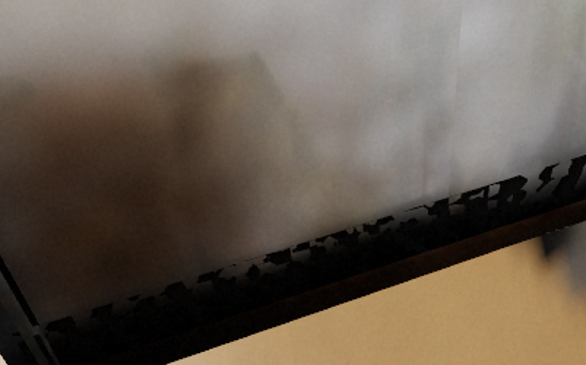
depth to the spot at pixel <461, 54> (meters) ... 1.24
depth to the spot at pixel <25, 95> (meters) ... 1.02
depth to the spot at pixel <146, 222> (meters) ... 1.24
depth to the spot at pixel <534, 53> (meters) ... 1.30
